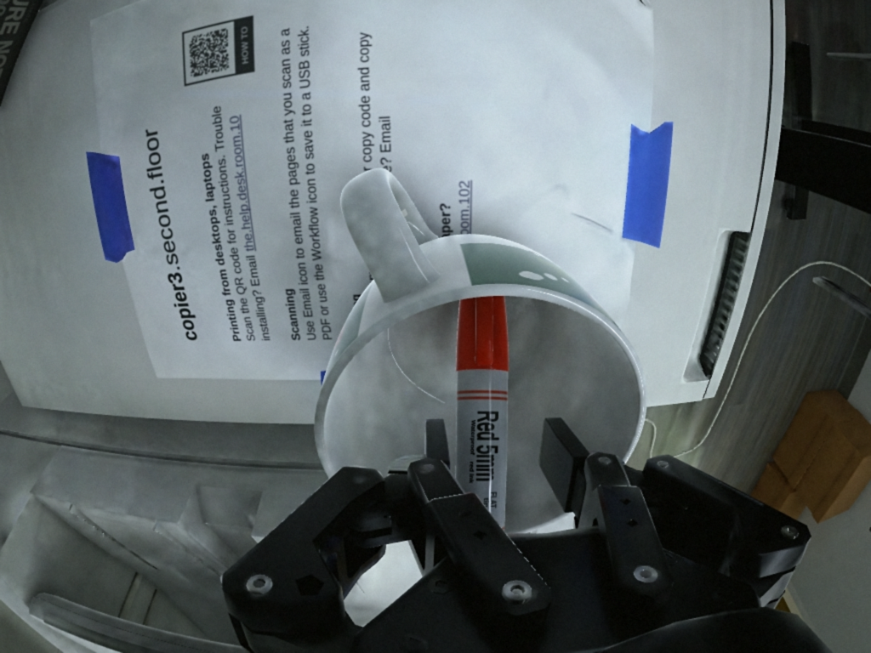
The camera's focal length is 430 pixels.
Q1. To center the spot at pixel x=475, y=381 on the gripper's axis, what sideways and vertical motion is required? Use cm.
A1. Go 0.6 cm left and 2.2 cm up.

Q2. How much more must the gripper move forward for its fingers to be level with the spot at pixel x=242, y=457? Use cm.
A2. Something like 7.6 cm.

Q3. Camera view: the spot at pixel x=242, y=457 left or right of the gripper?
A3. Left!

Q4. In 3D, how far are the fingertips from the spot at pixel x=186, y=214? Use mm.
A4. Something like 180 mm.

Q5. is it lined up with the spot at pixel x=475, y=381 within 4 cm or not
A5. Yes

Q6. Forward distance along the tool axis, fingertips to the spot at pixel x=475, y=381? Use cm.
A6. The spot at pixel x=475, y=381: 1.1 cm.

